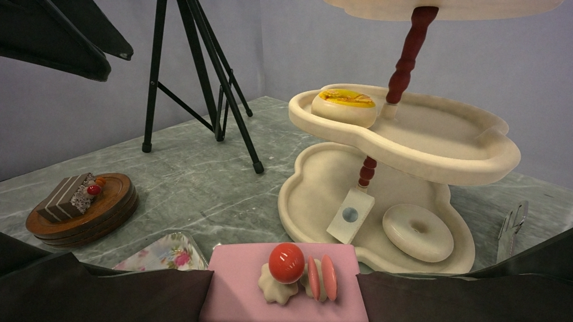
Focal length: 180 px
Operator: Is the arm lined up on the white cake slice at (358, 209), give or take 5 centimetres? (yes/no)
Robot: No.
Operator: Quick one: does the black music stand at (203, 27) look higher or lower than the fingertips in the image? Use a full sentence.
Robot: The black music stand at (203, 27) is higher in the image.
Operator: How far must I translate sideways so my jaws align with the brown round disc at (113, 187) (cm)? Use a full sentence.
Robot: Lining my fingers up with the brown round disc at (113, 187) takes a sideways move of 26.6 centimetres left.
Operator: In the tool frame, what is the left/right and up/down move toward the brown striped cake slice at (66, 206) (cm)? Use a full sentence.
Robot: The sideways and vertical offset from the gripper's axis to the brown striped cake slice at (66, 206) is 27.3 centimetres left and 3.6 centimetres down.
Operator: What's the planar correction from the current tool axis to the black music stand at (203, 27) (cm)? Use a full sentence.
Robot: Before approaching the black music stand at (203, 27), the arm must first move 12.6 centimetres left and 21.2 centimetres up.
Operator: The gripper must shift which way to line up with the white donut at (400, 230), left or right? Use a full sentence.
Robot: From the hand's current position, the white donut at (400, 230) is to the right.
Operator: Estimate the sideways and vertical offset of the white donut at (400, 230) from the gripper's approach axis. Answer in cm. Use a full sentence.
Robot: The in-plane displacement from the gripper axis to the white donut at (400, 230) amounts to 13.6 centimetres right and 5.9 centimetres down.
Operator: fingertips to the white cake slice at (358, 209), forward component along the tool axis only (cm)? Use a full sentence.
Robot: The approach-axis offset between the TCP and the white cake slice at (358, 209) is 12.6 centimetres.
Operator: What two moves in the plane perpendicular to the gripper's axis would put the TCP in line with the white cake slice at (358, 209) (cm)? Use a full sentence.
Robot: The in-plane displacement from the gripper axis to the white cake slice at (358, 209) amounts to 8.6 centimetres right and 3.4 centimetres down.
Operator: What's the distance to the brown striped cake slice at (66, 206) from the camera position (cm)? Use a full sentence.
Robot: The depth of the brown striped cake slice at (66, 206) is 22.9 centimetres.
